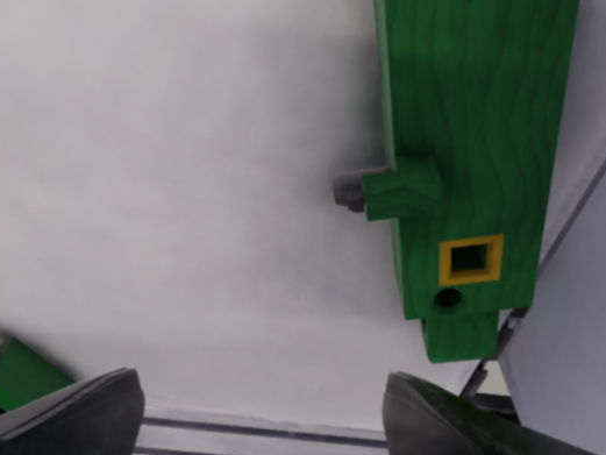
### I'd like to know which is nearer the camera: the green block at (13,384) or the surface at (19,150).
surface at (19,150)

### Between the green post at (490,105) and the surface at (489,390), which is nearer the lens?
green post at (490,105)

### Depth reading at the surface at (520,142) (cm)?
13

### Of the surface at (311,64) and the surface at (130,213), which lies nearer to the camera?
surface at (311,64)

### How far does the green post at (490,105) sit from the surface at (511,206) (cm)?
3

